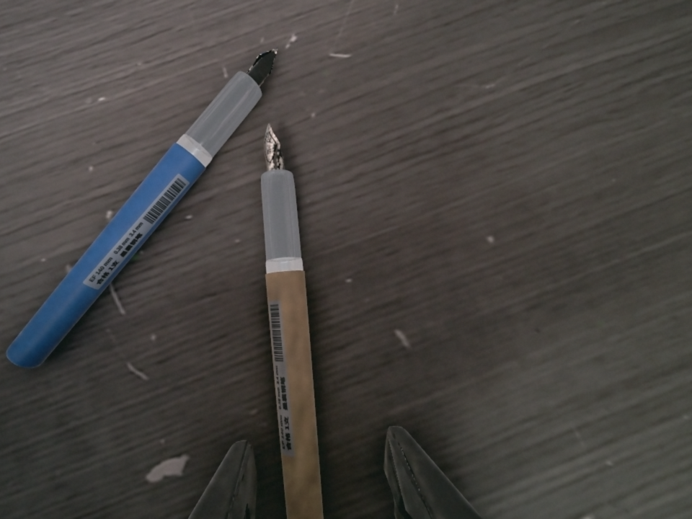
- depth at the blue pen seen at 127,240 (centimeters): 9.1
- range to the tan pen seen at 294,306 (centimeters): 9.3
- depth reading for the surface at 61,488 (centimeters): 8.8
- farther from camera (the surface at 9,465 vs the surface at 478,40): surface at 478,40
- distance between the tan pen seen at 294,306 and the blue pen seen at 127,240 (centimeters): 5.4
- viewer distance to the surface at 98,172 (centimeters): 10.1
- 3D dist the surface at 109,449 to the surface at 9,465 (centimeters): 3.1
